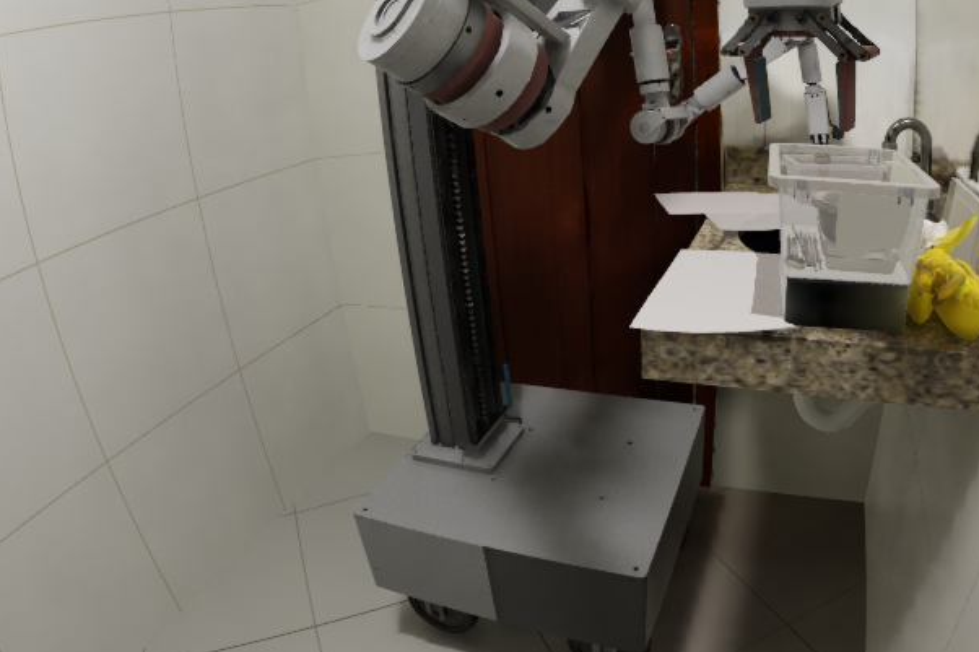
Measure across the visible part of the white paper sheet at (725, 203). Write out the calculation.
Actual size ~ 22.3 cm
Endpoints: (660, 203), (772, 203)
Size in the image = 772 - 660 = 112 px
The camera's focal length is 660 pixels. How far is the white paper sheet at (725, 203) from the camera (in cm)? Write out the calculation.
Distance from the camera = focal length * actual size / size in the image = 660 * 22.3 / 112 = 131.4 cm
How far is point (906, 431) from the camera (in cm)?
119.6
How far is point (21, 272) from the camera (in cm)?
97.9
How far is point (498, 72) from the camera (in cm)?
35.4
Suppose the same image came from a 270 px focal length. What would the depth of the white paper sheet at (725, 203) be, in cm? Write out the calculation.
Distance from the camera = focal length * actual size / size in the image = 270 * 22.3 / 112 = 53.8 cm
